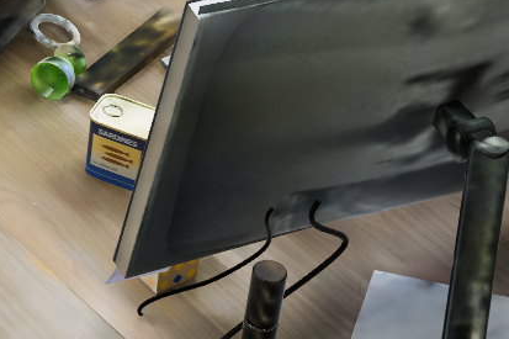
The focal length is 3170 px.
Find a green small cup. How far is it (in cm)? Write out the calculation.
Location: (61, 73)
Endpoints: (38, 92), (80, 50)
Apparent size = sqrt((80 - 38)**2 + (92 - 50)**2) = 59 px
Actual size ~ 7.1 cm
Distance = focal length * actual size / apparent size = 3170 * 7.1 / 59 = 381.5 cm
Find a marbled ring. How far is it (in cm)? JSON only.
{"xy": [35, 20], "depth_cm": 378.9}
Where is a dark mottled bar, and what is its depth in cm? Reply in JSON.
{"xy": [95, 79], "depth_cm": 369.7}
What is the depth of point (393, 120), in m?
3.236
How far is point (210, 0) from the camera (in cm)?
305.2
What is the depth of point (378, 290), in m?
3.453
